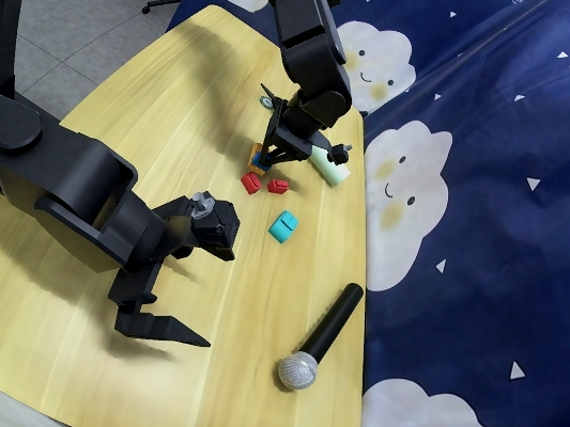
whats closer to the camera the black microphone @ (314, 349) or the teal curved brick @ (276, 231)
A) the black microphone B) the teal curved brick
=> A
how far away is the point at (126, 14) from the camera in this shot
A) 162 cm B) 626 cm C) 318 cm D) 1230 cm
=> A
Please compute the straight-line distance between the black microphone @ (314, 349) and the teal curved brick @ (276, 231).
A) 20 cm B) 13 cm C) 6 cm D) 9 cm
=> A
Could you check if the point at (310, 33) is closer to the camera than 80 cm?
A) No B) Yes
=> B
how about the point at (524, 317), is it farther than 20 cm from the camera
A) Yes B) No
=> A
